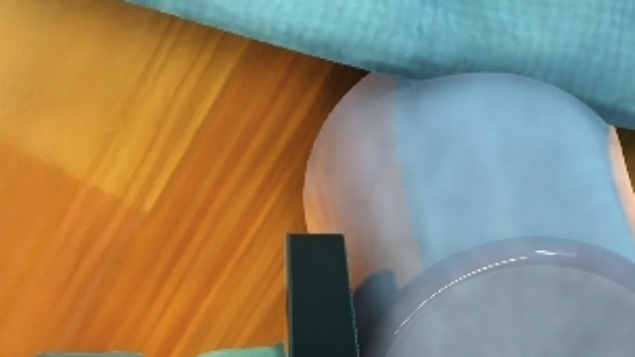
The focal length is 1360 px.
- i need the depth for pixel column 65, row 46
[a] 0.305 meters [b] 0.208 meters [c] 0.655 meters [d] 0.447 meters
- b
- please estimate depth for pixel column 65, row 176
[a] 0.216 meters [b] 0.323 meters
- a
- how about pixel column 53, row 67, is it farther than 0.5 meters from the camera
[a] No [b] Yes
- a
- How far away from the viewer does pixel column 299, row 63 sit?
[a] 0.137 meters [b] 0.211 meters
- b
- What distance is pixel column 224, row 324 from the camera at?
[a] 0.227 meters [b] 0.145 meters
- a
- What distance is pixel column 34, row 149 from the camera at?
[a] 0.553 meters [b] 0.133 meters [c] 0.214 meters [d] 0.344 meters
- c
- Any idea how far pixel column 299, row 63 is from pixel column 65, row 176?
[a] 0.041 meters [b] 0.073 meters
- a
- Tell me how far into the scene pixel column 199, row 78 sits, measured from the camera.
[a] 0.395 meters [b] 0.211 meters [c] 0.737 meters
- b
